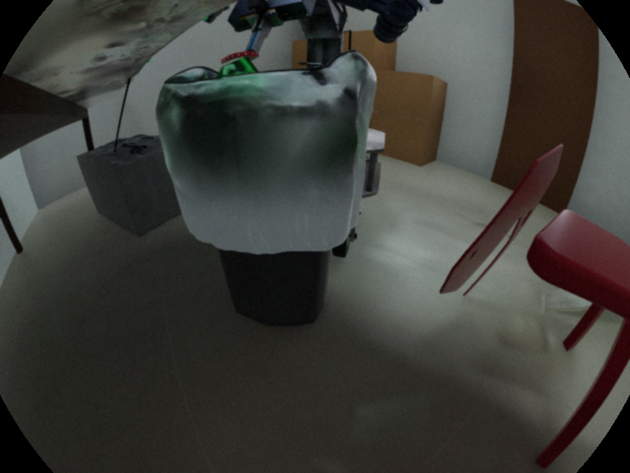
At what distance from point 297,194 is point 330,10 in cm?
69.2

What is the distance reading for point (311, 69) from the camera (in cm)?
32.3

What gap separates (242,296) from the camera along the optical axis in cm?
60.2

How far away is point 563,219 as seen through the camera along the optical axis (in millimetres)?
292

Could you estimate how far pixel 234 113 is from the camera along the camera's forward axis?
29.0 cm

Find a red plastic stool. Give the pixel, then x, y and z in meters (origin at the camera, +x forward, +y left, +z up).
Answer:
(558, 249), at (0.211, -0.330, -0.017)

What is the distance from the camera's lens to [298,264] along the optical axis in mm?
515

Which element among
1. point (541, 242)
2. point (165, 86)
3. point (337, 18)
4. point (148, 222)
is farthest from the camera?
point (148, 222)

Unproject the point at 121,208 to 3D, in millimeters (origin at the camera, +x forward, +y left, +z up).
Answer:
(891, 915, 134)

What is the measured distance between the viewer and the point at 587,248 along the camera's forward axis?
213 mm

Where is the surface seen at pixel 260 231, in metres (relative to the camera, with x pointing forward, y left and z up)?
(0.402, 0.092, 0.008)

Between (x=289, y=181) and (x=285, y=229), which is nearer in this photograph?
(x=289, y=181)

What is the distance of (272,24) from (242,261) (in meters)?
0.49

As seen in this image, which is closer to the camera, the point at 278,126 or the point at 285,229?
the point at 278,126

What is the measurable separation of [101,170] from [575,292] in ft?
5.15

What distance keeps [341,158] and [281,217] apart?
0.14m

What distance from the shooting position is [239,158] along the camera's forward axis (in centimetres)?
32.2

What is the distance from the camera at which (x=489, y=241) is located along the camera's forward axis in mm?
317
